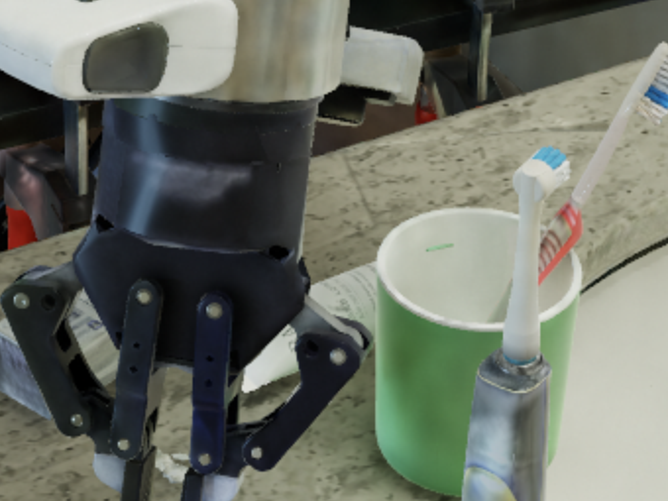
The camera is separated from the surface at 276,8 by 133 centimetres.
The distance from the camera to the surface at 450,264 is 151 centimetres.
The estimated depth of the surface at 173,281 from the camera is 139 centimetres.
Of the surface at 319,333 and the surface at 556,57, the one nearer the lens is the surface at 319,333.
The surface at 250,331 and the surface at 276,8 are 12 centimetres apart.
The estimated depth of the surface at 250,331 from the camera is 139 centimetres.
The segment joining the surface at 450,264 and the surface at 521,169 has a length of 28 centimetres.
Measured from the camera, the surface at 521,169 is 123 centimetres away.
